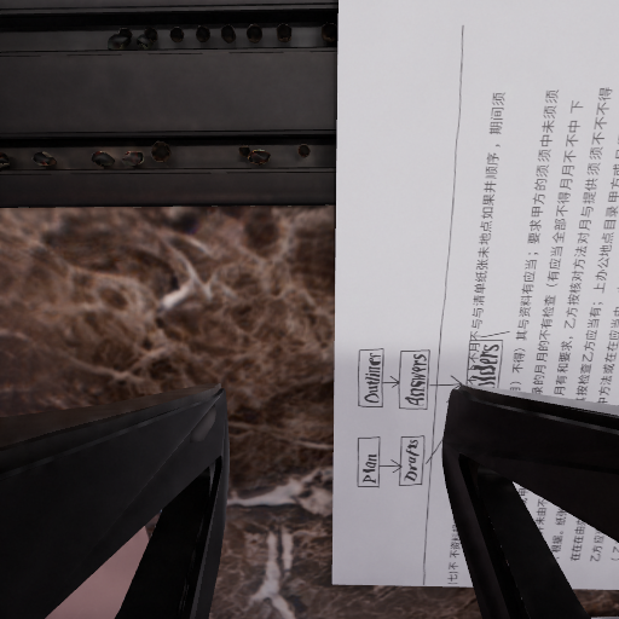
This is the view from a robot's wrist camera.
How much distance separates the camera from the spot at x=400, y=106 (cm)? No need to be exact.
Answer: 12 cm
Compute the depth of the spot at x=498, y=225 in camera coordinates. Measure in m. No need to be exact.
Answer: 0.13 m
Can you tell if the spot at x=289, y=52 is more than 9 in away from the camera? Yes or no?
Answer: no
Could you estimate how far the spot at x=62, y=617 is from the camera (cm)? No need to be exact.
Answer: 18 cm
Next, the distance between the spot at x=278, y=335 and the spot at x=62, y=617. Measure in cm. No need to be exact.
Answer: 14 cm
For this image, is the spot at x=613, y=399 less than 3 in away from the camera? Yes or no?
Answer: no
